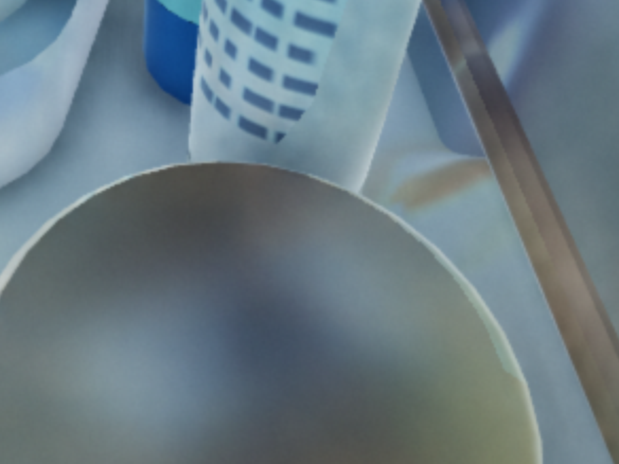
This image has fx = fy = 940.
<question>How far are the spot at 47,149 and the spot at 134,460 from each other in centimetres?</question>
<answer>8.9 cm.</answer>
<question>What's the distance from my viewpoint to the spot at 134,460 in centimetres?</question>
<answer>9.1 cm.</answer>
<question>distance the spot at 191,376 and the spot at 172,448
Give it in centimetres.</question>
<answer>0.8 cm.</answer>
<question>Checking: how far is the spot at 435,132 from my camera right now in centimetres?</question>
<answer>19.3 cm.</answer>
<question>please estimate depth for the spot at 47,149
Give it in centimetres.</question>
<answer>16.6 cm.</answer>
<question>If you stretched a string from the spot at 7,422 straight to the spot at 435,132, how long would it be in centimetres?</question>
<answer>12.1 cm.</answer>
